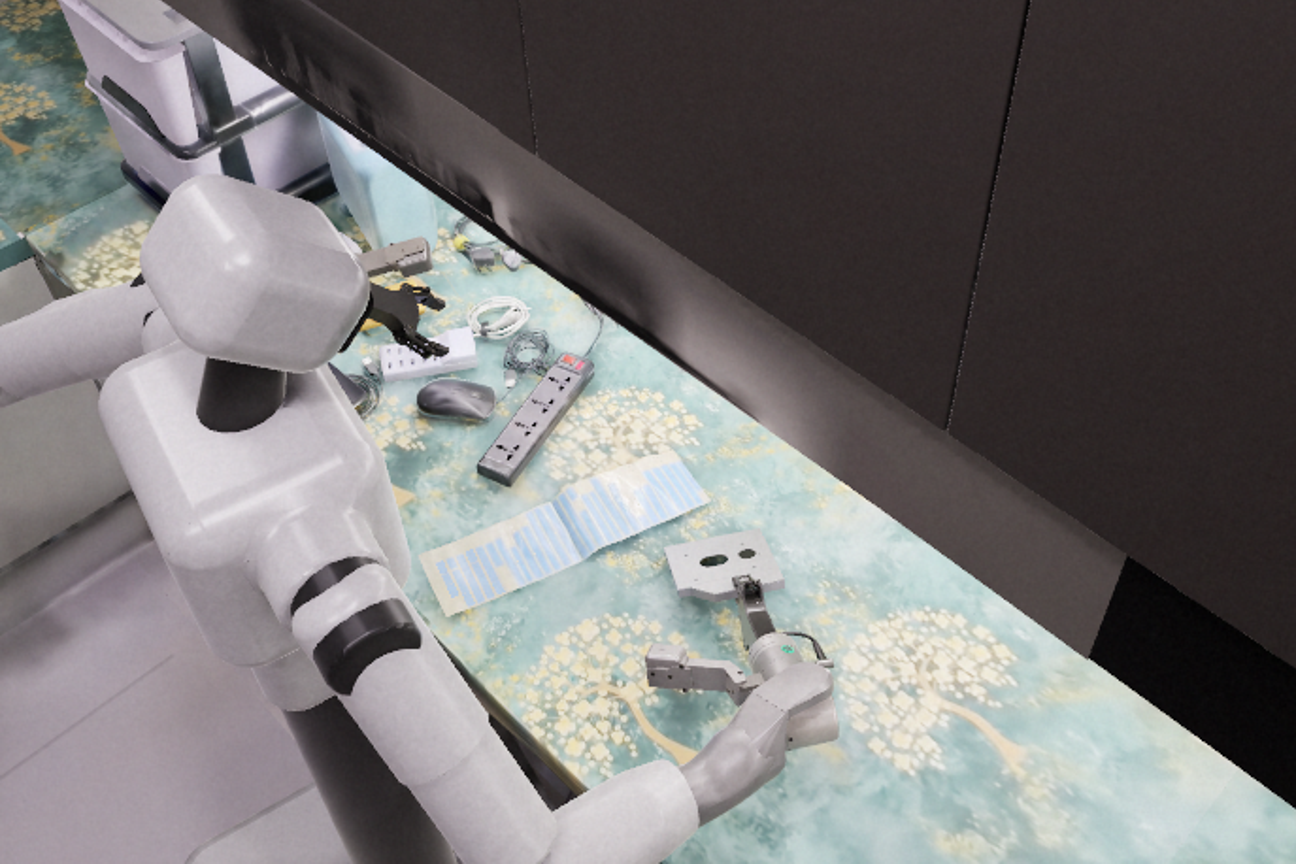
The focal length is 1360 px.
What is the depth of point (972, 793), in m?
1.524
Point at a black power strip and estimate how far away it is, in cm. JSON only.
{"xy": [527, 438], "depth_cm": 184.1}
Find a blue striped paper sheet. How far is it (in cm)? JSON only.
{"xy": [536, 553], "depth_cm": 174.1}
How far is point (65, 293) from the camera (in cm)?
224.7
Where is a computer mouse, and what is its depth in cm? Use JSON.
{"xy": [438, 402], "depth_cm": 188.5}
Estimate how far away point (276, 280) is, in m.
1.072
